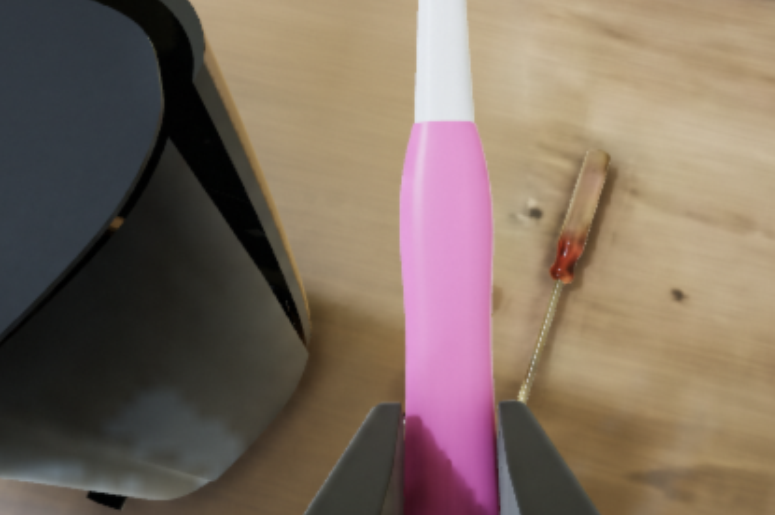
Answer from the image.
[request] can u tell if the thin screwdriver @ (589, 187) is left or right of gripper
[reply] right
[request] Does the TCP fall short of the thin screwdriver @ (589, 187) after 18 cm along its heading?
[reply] yes
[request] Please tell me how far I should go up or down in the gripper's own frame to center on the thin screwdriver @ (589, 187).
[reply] down: 11.1 cm
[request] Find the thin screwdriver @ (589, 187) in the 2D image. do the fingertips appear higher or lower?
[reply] lower
